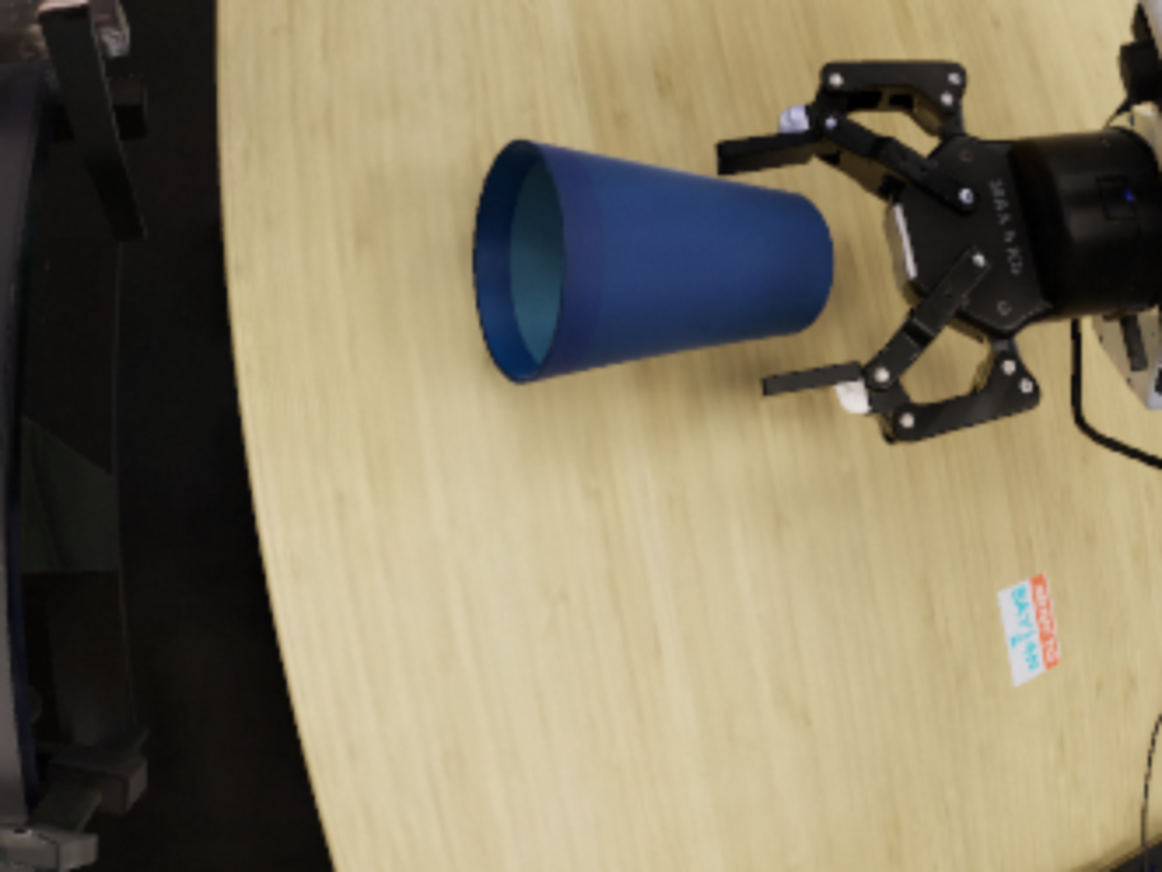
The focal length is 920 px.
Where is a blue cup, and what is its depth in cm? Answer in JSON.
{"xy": [726, 264], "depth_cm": 31.6}
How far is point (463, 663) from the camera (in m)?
0.329
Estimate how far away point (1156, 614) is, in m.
0.495
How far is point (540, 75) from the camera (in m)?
0.372
